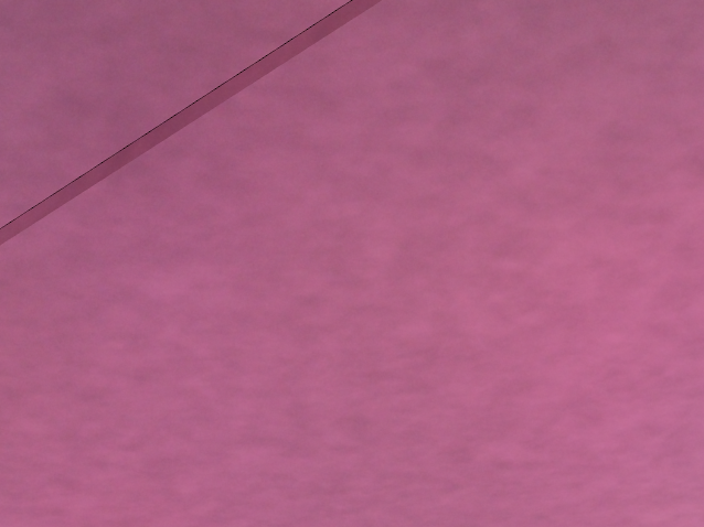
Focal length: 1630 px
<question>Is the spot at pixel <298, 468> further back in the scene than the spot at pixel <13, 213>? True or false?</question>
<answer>true</answer>
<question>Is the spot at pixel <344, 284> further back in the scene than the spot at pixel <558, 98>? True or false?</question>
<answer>true</answer>
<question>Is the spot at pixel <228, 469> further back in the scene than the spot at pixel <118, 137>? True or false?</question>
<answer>true</answer>
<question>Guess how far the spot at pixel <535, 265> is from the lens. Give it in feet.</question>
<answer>I'd estimate 5.4 ft.</answer>
